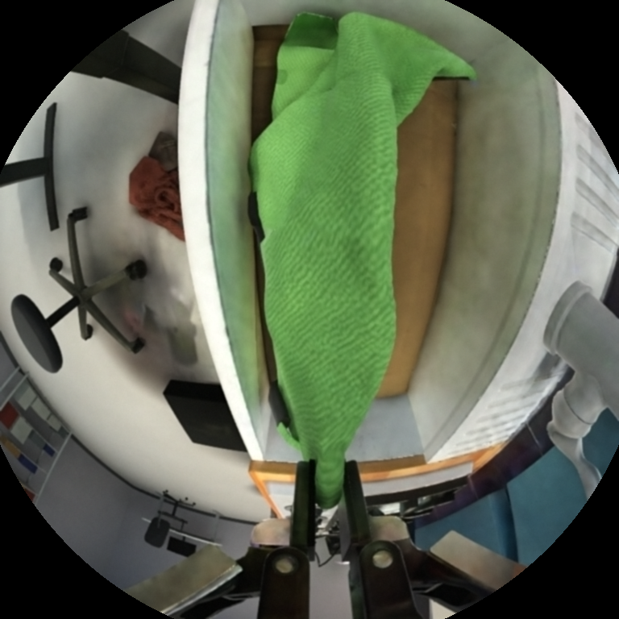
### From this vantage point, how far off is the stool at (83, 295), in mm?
Close to 587 mm.

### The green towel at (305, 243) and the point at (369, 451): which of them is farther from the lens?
My answer is the point at (369, 451).

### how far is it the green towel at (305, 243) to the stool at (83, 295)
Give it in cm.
Looks like 100.5 cm.

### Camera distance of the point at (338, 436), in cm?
It's about 6.8 cm away.

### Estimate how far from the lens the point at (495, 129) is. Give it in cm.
Depth: 7.7 cm.

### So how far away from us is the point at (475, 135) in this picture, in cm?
9.7 cm.

